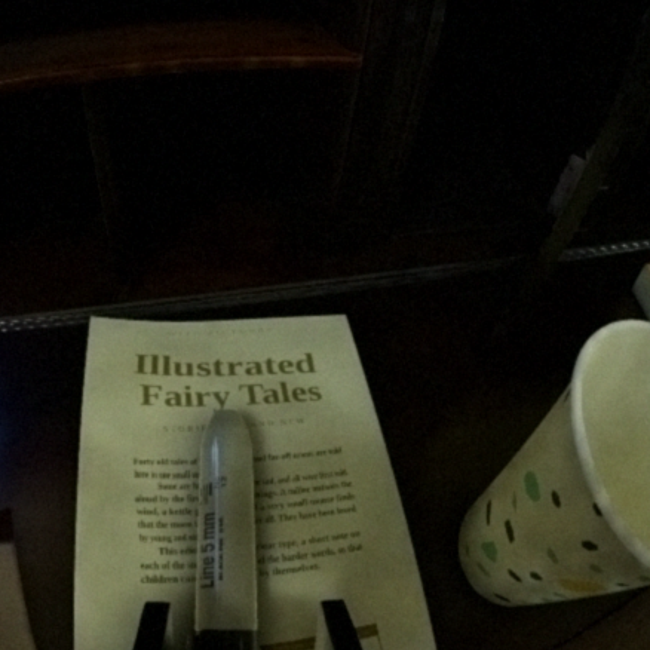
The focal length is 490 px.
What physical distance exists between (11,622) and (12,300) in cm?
17.6

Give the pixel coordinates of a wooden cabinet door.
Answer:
[634, 77]

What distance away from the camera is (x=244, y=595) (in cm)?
14.1

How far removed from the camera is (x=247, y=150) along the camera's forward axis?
36.1cm

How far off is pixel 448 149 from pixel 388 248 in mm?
153

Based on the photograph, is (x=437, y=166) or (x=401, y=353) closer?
(x=401, y=353)

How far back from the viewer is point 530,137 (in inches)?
14.32

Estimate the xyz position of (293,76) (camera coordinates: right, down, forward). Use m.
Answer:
(-0.015, -0.152, 0.273)

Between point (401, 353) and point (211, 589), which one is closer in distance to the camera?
point (211, 589)

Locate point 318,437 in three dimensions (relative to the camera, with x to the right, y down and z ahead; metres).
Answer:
(-0.002, 0.047, 0.204)

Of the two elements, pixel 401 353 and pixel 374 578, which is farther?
pixel 401 353

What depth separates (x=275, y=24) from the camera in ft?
0.686

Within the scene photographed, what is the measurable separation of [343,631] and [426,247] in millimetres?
254

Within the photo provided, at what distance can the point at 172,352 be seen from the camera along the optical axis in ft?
0.701

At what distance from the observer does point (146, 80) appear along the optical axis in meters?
0.388

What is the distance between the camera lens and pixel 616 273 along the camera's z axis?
0.349 m

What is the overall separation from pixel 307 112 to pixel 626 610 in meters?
0.321

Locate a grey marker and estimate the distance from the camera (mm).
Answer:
(214, 579), 142 mm

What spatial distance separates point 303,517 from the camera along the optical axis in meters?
0.180
